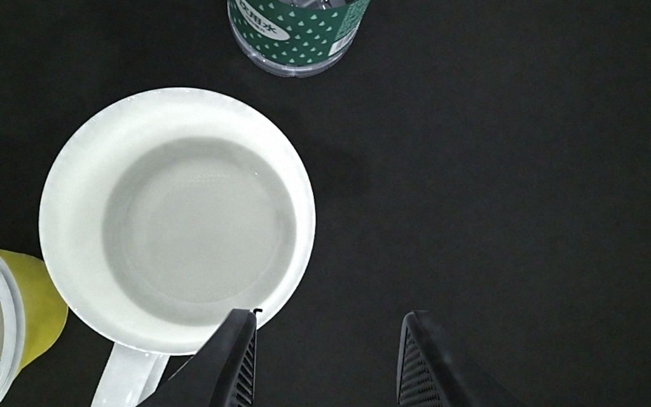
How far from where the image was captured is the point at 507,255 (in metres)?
0.270

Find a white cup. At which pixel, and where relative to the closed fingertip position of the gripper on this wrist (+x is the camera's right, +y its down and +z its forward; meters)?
(157, 235), offset (-0.077, -0.018, 0.116)

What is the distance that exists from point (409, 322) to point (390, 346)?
0.152 m

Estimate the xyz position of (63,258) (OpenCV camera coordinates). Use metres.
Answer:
(-0.081, 0.017, 0.162)

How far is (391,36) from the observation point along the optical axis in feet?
0.893

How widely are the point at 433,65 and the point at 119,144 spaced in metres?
0.162

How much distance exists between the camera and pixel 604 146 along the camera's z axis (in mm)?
285

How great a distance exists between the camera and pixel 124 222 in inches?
9.34

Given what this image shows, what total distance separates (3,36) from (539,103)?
26.8cm

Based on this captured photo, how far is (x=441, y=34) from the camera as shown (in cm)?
27.7

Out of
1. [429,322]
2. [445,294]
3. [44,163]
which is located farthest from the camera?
[445,294]

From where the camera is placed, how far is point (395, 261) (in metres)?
0.261

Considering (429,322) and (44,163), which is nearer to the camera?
(429,322)

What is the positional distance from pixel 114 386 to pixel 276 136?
0.306ft

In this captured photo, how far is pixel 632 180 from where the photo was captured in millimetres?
286

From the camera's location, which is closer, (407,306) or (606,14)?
(407,306)

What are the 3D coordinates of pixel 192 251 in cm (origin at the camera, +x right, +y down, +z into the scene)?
(-6.1, 2.2, 24.1)

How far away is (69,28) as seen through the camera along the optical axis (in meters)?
0.248
